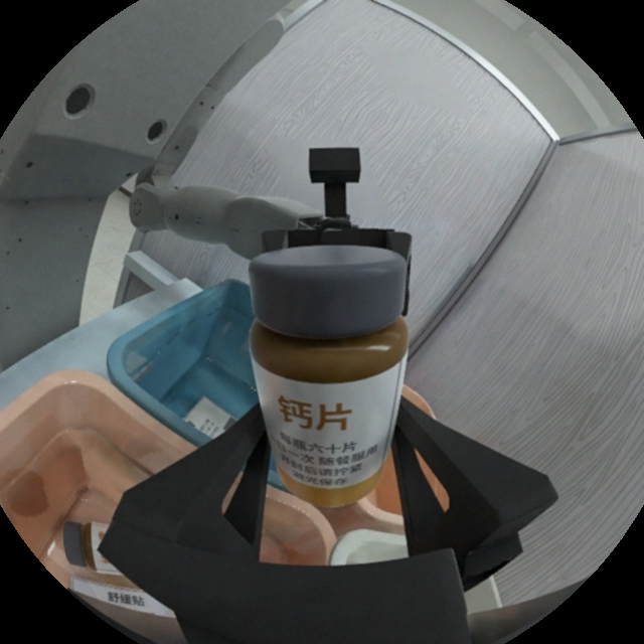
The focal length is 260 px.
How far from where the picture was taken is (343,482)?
3.17 inches

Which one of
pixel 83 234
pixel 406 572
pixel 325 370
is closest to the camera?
pixel 406 572

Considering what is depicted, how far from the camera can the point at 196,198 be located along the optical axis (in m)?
0.341

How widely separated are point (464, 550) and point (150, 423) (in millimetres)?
173

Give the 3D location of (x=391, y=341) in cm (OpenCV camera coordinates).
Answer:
(1.9, 0.5, 6.6)

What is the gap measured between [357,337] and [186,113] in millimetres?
519

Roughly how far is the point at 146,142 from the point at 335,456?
1.108 ft

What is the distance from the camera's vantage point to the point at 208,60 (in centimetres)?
15.8

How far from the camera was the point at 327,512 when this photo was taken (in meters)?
0.208

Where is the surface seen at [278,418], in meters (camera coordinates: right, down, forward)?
(-0.013, 0.029, 0.074)

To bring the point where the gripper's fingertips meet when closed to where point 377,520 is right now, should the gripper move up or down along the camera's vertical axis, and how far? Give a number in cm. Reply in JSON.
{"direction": "down", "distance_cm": 13.2}

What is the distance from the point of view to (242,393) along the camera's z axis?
439 mm

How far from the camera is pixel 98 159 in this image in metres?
0.150

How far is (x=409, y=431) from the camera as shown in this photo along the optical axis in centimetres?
7.8

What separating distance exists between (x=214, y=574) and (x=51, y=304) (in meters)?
0.433

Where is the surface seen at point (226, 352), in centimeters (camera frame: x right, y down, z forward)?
(-17.8, 5.7, 45.3)

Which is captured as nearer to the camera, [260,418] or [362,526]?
[260,418]

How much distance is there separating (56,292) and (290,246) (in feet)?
1.177

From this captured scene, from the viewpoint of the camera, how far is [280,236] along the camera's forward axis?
0.177m

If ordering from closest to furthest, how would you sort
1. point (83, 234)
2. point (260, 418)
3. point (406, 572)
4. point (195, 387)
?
point (406, 572)
point (260, 418)
point (83, 234)
point (195, 387)

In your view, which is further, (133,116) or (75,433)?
(133,116)

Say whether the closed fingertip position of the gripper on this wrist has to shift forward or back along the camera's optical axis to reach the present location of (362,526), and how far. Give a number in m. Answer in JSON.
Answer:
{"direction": "forward", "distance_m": 0.086}

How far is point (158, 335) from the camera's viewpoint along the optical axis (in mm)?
223

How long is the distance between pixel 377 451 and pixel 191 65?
36.5 centimetres

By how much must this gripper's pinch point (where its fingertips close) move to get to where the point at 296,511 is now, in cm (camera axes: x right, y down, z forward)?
(-2.1, 9.6, 3.6)

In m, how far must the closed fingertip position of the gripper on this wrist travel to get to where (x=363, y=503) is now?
0.138

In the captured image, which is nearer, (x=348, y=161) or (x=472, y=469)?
(x=472, y=469)
